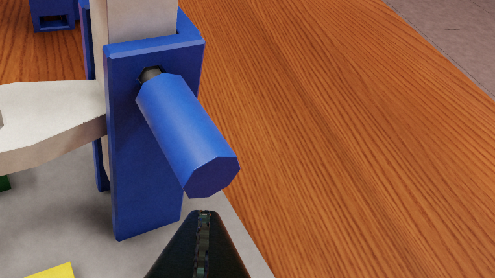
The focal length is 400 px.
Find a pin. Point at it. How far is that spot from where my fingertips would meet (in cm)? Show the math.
Where the fingertips would meet: pixel (202, 232), depth ≈ 9.2 cm
Pin: pixel (167, 109), depth ≈ 11.9 cm
Ahead = object depth - fingertip depth = 11.9 - 9.2 = 2.7 cm
Right of the fingertips ≈ -1.1 cm
Down from the fingertips ≈ -2.8 cm
Straight-line distance = √(ahead² + right² + down²) = √(2.7² + (-1.1)² + (-2.8)²) = 4.0 cm
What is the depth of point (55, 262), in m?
0.19
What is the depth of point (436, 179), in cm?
27.7
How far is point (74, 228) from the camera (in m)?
0.20
